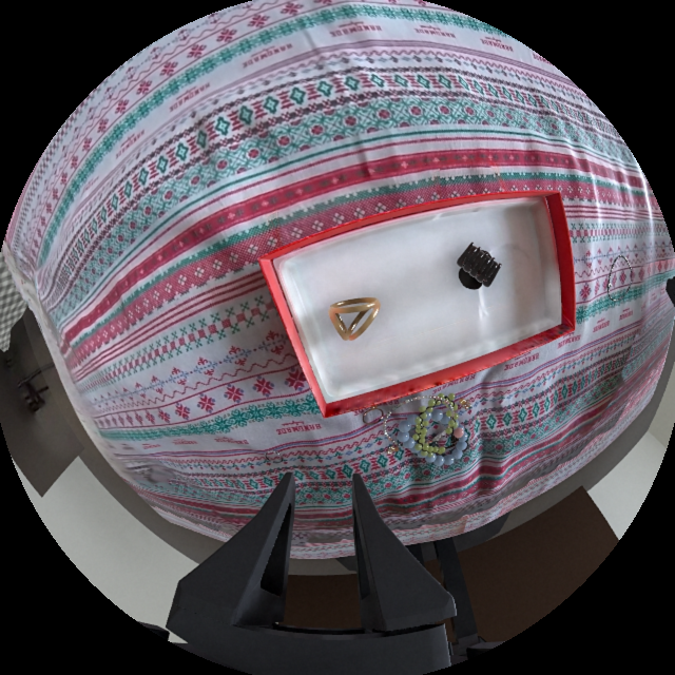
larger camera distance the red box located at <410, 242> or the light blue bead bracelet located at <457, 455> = light blue bead bracelet
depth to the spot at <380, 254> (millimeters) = 126
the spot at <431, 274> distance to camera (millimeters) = 128
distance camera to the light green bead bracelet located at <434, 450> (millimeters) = 204
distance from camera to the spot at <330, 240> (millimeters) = 114
